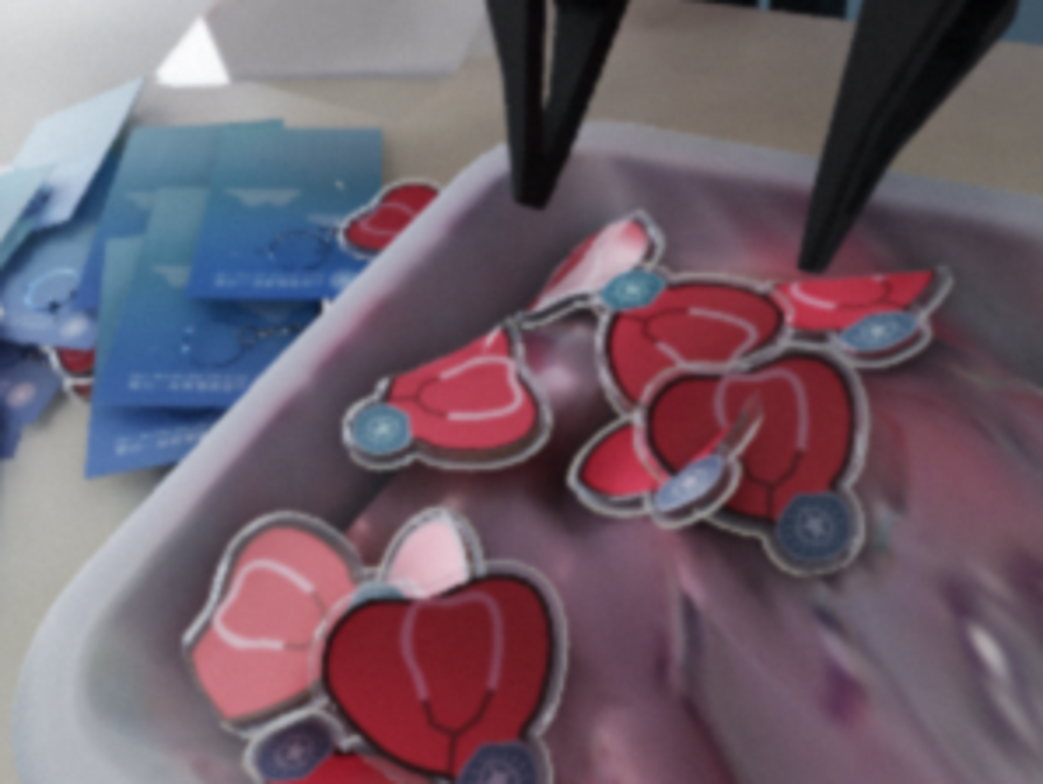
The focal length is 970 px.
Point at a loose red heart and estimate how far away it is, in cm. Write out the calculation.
Location: (481, 411)
Endpoints: (360, 464), (537, 378)
Size in pixels = √((537 - 360)² + (464 - 378)²) = 197 px
Real size ≈ 5.3 cm
Distance from the camera = focal length · real size / size in pixels = 970 · 5.3 / 197 = 26.1 cm
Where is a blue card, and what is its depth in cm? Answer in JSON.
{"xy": [131, 204], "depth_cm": 46.3}
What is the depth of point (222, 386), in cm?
37.5
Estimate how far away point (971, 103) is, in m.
0.416
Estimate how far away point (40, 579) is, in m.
0.347
